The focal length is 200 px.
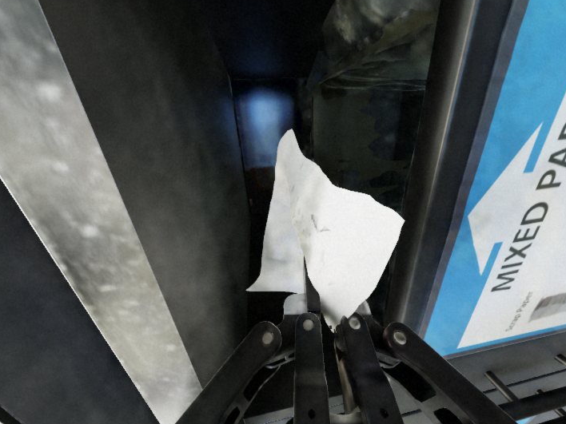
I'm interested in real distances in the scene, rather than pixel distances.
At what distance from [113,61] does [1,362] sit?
94.7cm

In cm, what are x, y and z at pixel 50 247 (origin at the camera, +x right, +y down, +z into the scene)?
(-8.9, 1.4, 8.0)

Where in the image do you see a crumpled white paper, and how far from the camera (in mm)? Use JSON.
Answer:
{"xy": [341, 223], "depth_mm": 93}

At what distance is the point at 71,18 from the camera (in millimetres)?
68

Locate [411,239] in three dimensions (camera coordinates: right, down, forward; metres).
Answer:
(0.086, 0.019, 0.128)

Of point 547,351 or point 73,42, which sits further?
point 547,351

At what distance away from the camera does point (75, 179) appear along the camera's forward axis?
73mm

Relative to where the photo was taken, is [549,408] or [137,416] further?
[137,416]

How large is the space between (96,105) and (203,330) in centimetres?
13.7

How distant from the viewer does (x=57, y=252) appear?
0.08 m

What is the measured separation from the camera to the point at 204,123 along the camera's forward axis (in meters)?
0.22

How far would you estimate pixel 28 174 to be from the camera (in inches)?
2.79

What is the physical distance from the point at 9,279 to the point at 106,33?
91.5 centimetres

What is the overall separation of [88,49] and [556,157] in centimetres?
22.6

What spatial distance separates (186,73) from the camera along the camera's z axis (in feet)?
0.60

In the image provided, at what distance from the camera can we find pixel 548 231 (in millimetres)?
128

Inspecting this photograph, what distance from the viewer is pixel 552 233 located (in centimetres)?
12.9

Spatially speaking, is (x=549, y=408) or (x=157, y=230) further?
(x=549, y=408)
